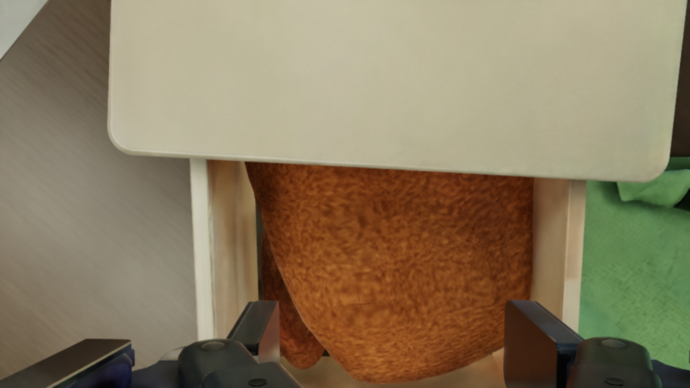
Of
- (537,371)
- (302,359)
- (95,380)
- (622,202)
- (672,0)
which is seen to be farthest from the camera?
(622,202)

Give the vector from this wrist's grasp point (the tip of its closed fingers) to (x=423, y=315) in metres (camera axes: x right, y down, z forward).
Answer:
(0.015, 0.005, 0.053)

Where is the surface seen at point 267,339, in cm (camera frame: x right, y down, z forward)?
(-1.6, 3.1, 13.1)

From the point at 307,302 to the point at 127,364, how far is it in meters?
0.113

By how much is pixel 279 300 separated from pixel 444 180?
74 millimetres

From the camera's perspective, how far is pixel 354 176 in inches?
7.93

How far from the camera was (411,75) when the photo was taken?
0.160 metres

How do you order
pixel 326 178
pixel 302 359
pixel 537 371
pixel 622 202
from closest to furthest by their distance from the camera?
pixel 537 371
pixel 326 178
pixel 302 359
pixel 622 202

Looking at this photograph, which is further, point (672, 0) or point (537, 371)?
point (672, 0)

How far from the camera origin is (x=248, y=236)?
24.2cm

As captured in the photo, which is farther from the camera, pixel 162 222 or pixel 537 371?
pixel 162 222

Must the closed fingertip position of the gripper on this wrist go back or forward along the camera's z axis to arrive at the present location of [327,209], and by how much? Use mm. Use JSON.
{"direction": "forward", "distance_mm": 46}

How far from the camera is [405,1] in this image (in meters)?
0.159

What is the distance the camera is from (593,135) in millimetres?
161

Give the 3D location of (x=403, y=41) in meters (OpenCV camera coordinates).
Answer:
(0.015, -0.040, 0.160)

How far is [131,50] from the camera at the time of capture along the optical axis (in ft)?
0.527

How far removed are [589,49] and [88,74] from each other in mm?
208

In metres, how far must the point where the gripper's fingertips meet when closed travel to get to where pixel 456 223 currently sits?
0.057

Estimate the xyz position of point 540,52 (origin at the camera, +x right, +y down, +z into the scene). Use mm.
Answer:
(51, -37, 159)

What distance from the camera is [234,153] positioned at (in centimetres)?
16.2

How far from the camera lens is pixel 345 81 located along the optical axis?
0.161 meters

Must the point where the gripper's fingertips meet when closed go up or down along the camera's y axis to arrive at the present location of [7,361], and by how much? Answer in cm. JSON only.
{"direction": "down", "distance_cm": 3.9}

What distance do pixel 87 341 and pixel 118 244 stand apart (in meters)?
0.177

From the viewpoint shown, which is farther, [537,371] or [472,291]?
[472,291]

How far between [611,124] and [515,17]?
0.037m

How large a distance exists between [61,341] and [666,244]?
0.894 feet

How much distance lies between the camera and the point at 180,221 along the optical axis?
0.274 m
